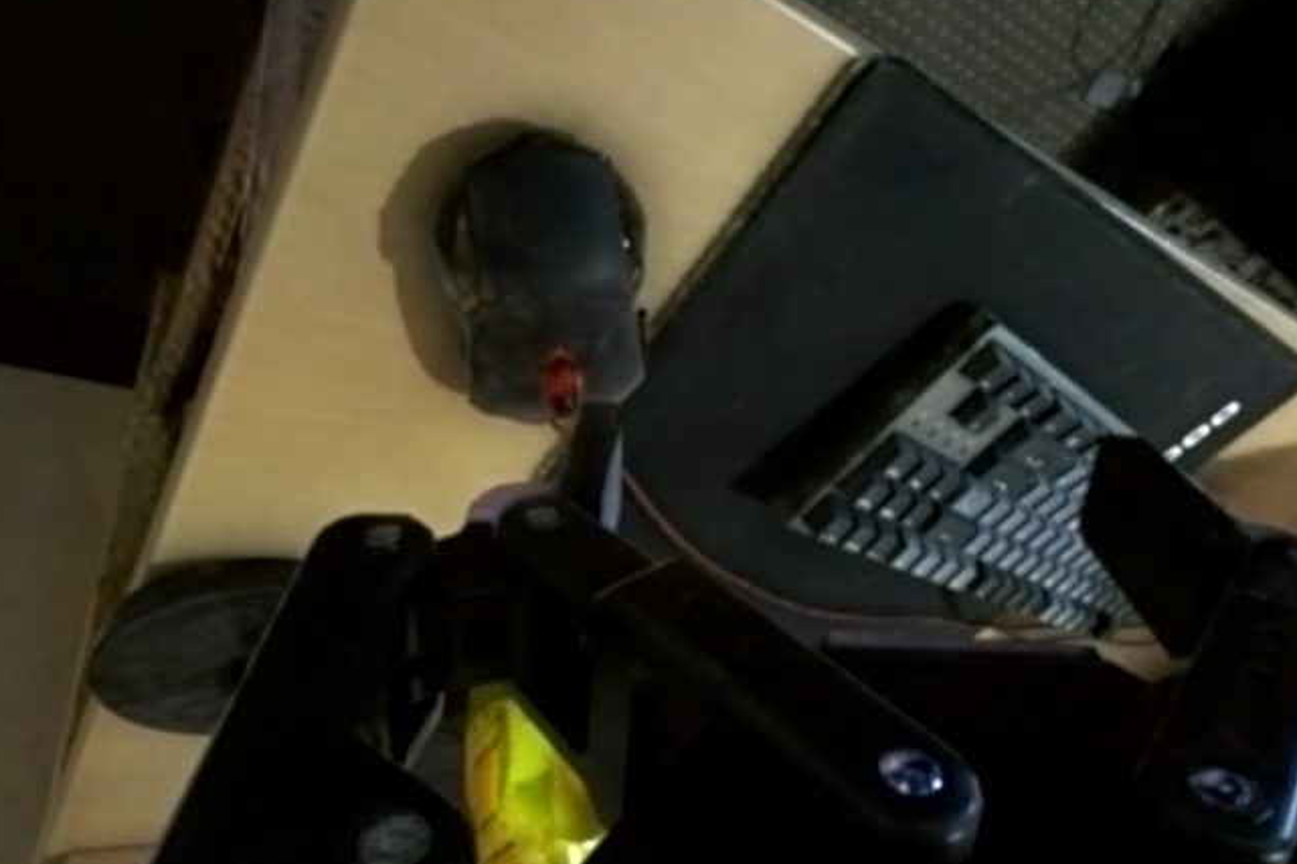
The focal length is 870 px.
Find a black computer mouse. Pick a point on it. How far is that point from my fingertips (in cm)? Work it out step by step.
Where the fingertips would meet: at (845, 432), depth ~ 17.0 cm
Black computer mouse: at (569, 302), depth ~ 26.6 cm
Ahead = object depth - fingertip depth = 26.6 - 17.0 = 9.6 cm
Right of the fingertips ~ -6.9 cm
Down from the fingertips ~ -3.5 cm
Total distance = sqrt(ahead**2 + right**2 + down**2) = sqrt(9.6**2 + (-6.9)**2 + (-3.5)**2) = 12.3 cm
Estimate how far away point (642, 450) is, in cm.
38.1
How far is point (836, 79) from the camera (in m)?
0.284
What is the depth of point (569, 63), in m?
0.255
